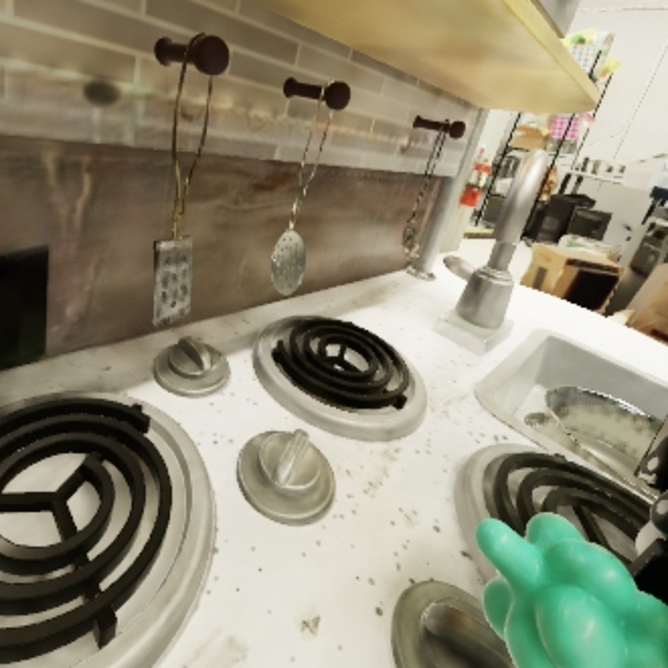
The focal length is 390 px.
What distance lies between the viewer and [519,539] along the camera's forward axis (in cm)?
13.8

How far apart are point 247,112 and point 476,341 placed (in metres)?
0.305

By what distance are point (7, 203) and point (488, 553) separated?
245 millimetres

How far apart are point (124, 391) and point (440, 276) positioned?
0.490 meters

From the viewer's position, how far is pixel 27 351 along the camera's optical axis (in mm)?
218

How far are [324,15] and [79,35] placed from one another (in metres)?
0.130

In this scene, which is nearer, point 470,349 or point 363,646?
point 363,646

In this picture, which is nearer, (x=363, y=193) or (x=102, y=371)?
(x=102, y=371)

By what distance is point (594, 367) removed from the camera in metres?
0.517

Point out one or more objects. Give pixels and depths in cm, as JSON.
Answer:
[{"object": "hob knob", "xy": [191, 357], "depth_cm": 26.1}, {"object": "hanging spatula", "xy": [173, 314], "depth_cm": 21.3}, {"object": "tap spout", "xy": [505, 245], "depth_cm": 40.8}, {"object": "teal toy", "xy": [581, 656], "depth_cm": 12.0}]

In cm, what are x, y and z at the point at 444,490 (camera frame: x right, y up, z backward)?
(5.2, -7.4, -26.4)

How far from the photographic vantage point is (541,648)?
0.129 m

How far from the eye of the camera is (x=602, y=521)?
280mm

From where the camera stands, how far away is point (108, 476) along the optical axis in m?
0.174

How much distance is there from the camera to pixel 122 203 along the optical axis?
210mm

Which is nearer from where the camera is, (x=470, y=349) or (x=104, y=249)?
(x=104, y=249)

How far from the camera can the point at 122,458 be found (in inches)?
7.23

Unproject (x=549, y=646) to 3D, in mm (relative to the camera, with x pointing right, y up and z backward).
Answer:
(45, -65, -125)
